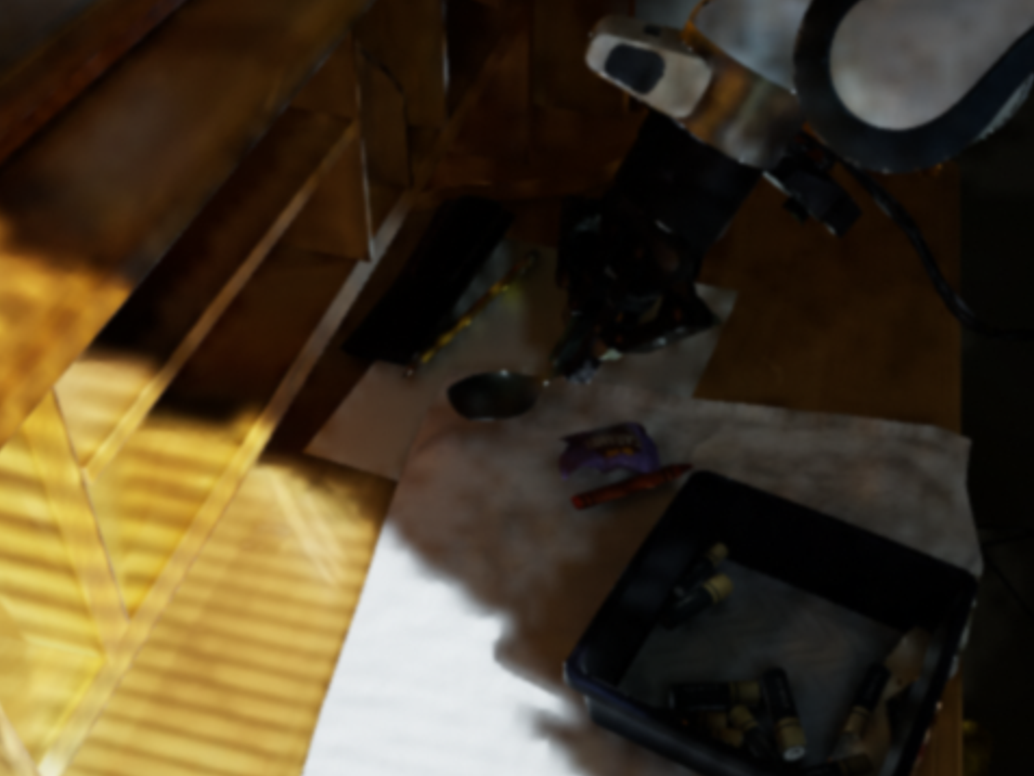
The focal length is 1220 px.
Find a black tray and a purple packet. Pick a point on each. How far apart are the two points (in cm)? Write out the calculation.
Black tray: at (805, 621), depth ~ 69.7 cm
Purple packet: at (631, 451), depth ~ 77.5 cm
Offset across the image ~ 13.6 cm
Depth offset = 77.5 - 69.7 = 7.8 cm
Total distance = sqrt(offset across the image**2 + depth offset**2) = sqrt(13.6**2 + 7.8**2) = 15.7 cm
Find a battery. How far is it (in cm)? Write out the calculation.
Pixel: (696, 694)
Opposite edges: (670, 694), (760, 694)
Size in the image = 760 - 670 = 90 px
Actual size ~ 4.8 cm
Distance = focal length * actual size / size in the image = 1220 * 4.8 / 90 = 65.1 cm
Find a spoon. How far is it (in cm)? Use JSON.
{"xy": [482, 393], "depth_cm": 77.3}
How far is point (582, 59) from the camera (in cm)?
105.9
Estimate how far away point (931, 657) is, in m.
0.649
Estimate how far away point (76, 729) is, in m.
0.454
